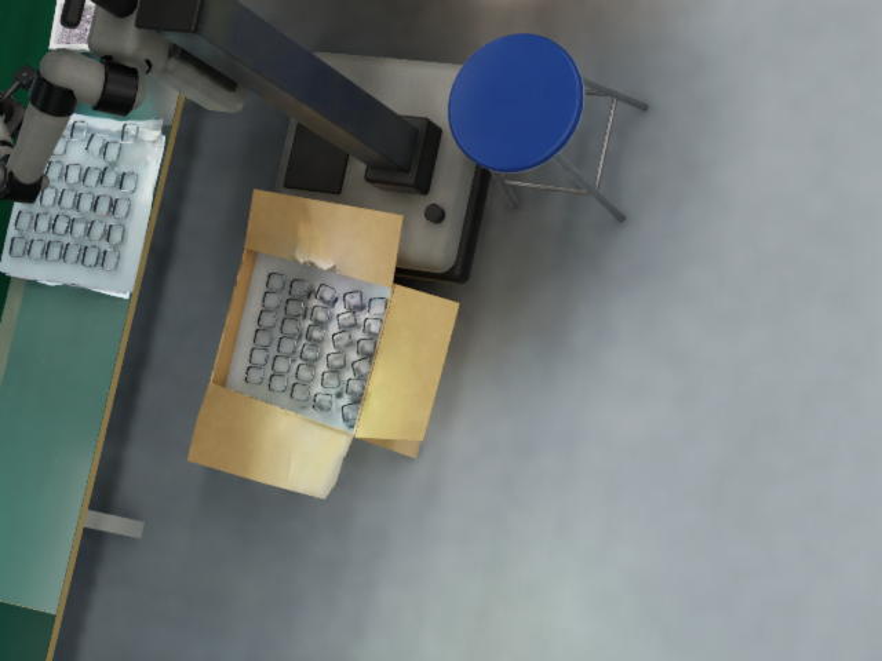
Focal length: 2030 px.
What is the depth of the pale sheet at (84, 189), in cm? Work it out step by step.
Physical size ≈ 36.5 cm
Opposite edges: (65, 284), (100, 117)
Apparent size = √((100 − 65)² + (284 − 117)²) = 171 px
Depth = focal length × physical size / apparent size = 2030 × 36.5 / 171 = 433.3 cm
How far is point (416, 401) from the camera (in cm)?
432.4
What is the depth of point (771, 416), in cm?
431.2
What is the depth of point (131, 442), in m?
4.925
